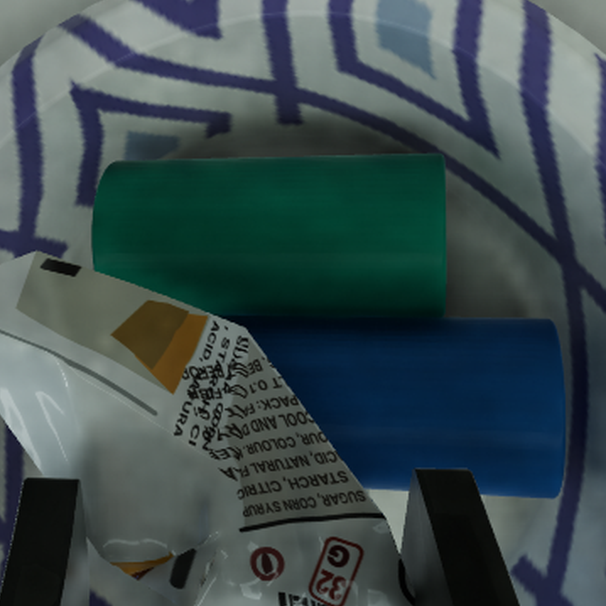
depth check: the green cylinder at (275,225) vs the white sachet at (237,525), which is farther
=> the green cylinder
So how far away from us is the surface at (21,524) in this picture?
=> 4.5 inches
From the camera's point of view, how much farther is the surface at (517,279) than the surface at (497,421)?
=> 1.1 inches
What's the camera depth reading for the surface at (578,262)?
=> 6.5 inches
